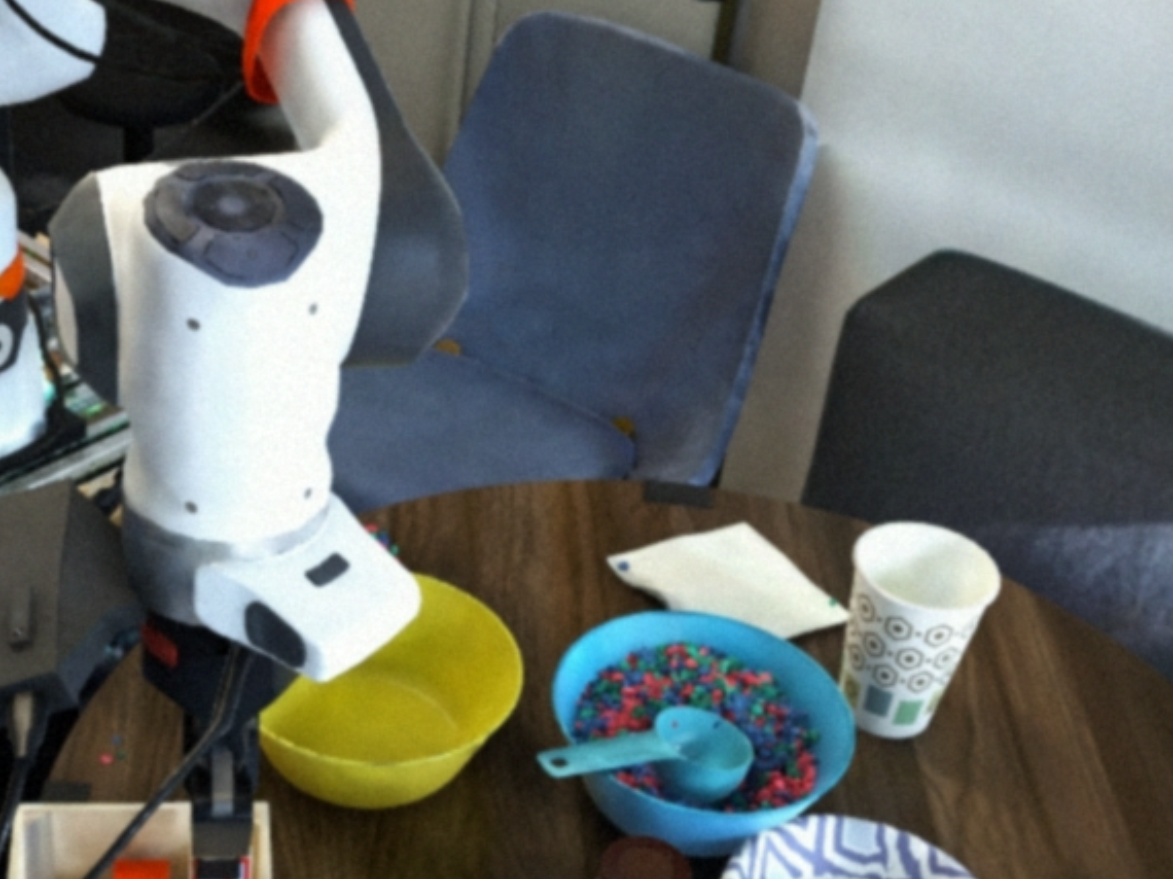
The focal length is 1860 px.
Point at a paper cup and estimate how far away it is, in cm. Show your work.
Pixel: (896, 657)
Endpoints: (908, 736), (930, 525)
Apparent span = sqrt((930 - 908)**2 + (736 - 525)**2) = 212 px
Real span ~ 13.3 cm
Depth = focal length * real span / apparent span = 1860 * 13.3 / 212 = 116.7 cm
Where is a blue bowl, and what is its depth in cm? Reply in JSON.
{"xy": [711, 840], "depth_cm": 104.0}
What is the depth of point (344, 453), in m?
2.530
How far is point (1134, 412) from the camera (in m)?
2.124
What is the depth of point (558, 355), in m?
2.806
